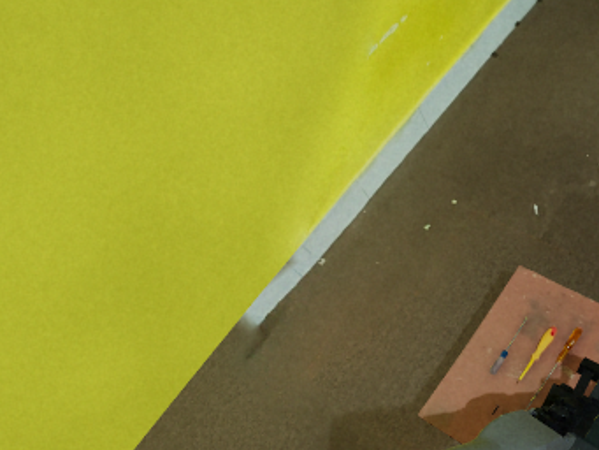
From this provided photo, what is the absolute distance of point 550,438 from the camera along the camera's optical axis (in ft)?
2.345

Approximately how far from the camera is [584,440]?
3.062 ft

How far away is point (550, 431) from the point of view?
73.8 cm

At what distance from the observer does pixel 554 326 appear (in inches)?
43.84

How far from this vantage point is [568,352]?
1079mm

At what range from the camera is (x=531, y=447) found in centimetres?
69.0

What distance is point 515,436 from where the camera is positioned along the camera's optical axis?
71.1 centimetres

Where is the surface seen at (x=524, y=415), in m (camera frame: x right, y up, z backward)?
(0.338, -0.298, -0.771)

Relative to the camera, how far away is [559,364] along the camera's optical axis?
3.530ft

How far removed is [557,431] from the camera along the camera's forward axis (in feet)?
2.516
